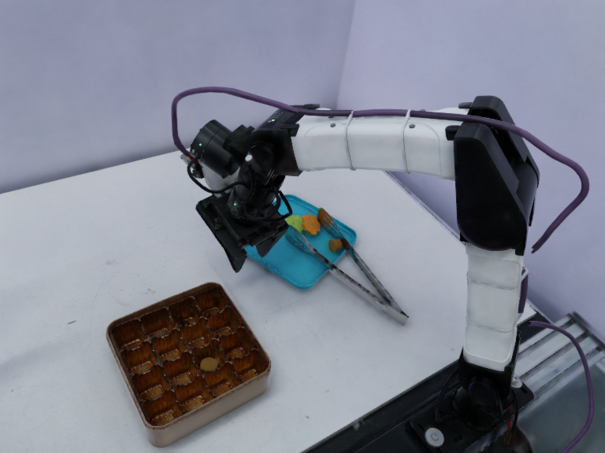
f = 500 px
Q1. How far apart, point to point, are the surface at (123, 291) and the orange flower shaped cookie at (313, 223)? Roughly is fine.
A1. 37 centimetres

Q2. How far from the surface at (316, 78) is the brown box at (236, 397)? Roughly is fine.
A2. 81 centimetres

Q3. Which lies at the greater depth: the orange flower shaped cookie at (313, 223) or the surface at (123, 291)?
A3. the orange flower shaped cookie at (313, 223)

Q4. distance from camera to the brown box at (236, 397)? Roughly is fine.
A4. 68 centimetres

